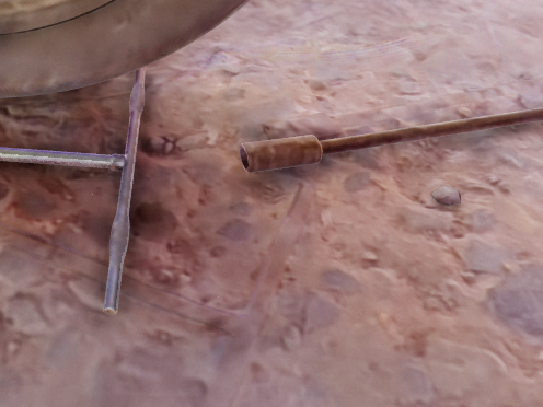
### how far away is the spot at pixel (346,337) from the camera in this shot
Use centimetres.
About 26.3 centimetres from the camera.

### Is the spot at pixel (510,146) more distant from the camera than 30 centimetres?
Yes.

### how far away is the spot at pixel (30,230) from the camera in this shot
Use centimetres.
Roughly 27.6 centimetres from the viewpoint.

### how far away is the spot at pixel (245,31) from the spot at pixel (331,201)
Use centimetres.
About 16.7 centimetres apart.

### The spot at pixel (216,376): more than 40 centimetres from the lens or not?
No.

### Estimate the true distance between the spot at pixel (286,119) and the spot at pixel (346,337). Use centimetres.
14.0 centimetres

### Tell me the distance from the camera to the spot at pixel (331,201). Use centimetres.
It's 32.1 centimetres away.

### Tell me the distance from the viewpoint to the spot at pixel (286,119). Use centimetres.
35.6 centimetres, roughly.

